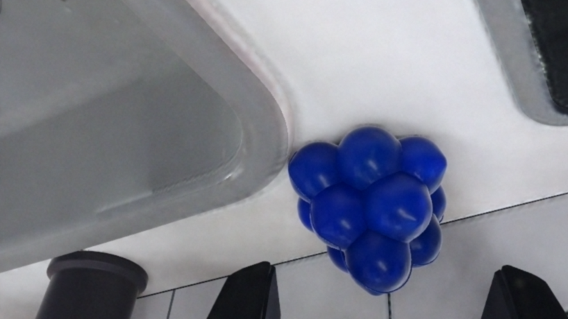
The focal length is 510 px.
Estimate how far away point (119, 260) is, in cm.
19.4
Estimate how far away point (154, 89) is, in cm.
19.6
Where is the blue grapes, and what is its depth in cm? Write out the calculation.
Pixel: (353, 181)
Edges: (353, 129), (404, 285)
Size in pixels = √((404 − 353)² + (285 − 129)²) = 164 px
Actual size ≈ 4.1 cm
Distance from the camera = focal length × actual size / size in pixels = 510 × 4.1 / 164 = 12.8 cm
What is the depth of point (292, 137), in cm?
13.8
